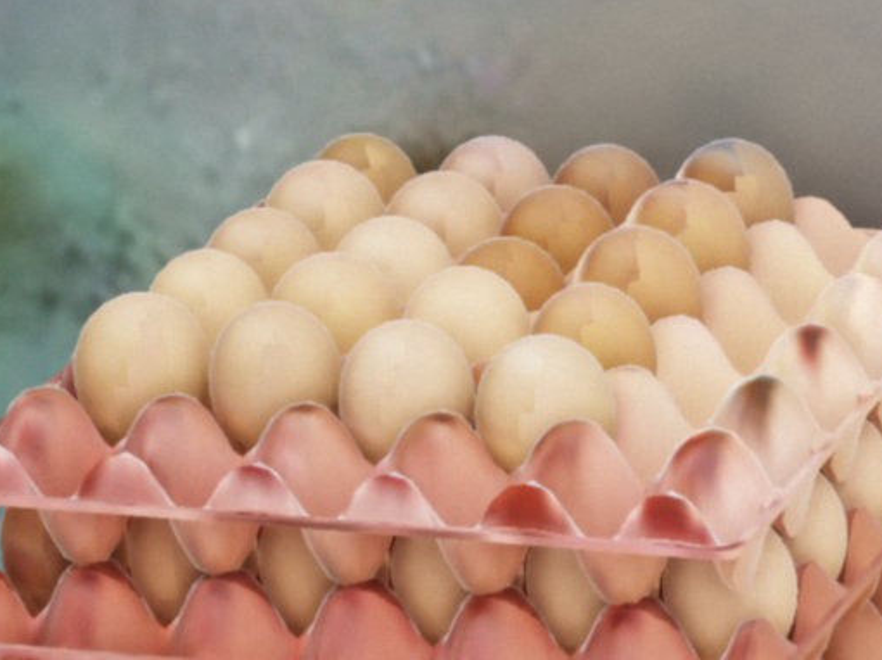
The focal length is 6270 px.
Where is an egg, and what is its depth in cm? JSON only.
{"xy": [538, 396], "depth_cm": 198.5}
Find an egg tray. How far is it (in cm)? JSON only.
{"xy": [801, 337], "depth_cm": 204.2}
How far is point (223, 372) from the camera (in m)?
2.026
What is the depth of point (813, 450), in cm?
199.8
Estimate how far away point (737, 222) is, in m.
2.129
